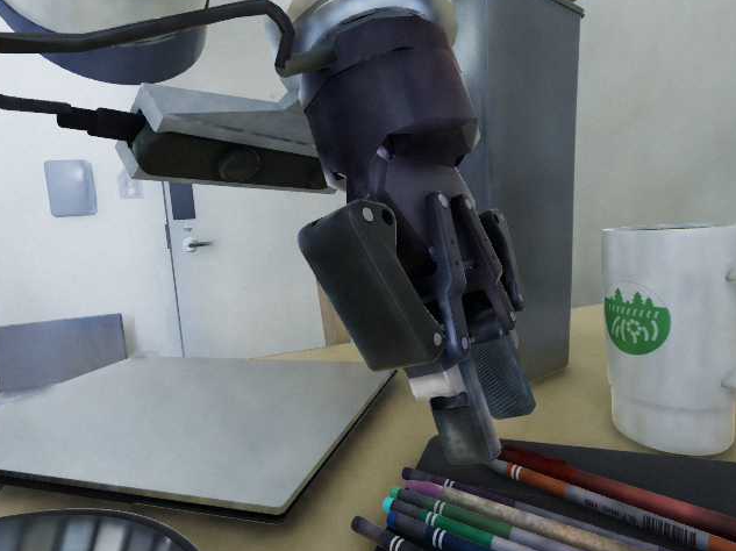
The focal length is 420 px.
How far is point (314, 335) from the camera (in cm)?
195.2
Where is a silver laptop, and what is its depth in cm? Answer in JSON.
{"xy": [216, 451], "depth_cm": 28.4}
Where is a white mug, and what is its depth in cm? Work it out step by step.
Pixel: (694, 373)
Endpoints: (717, 223), (717, 453)
Size in pixels = 453 − 223 = 230 px
Actual size ≈ 14.7 cm
Depth = focal length × actual size ÷ size in pixels = 420 × 14.7 ÷ 230 = 26.8 cm
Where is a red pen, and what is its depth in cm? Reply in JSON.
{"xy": [567, 476], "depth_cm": 22.9}
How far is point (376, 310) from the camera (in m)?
0.139
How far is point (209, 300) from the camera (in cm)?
180.0
